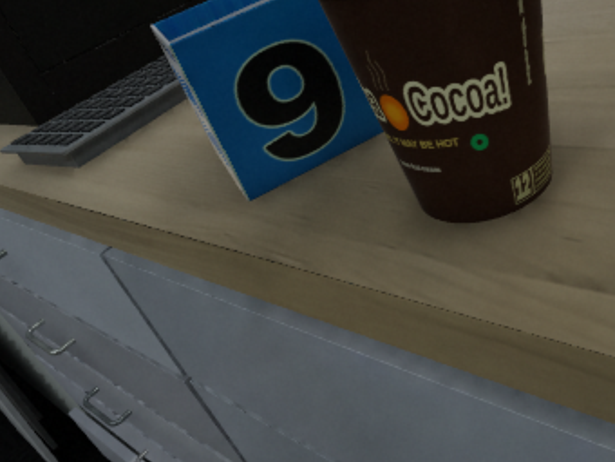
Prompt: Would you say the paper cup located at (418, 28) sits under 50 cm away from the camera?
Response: Yes.

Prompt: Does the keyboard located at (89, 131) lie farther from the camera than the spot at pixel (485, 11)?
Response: Yes.

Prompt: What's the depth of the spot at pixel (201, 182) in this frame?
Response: ~38.8 cm.

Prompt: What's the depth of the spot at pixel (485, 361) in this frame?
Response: ~21.2 cm.

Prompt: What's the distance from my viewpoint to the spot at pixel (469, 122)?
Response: ~21.0 cm.

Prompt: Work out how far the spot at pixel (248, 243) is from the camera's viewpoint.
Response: ~30.1 cm.

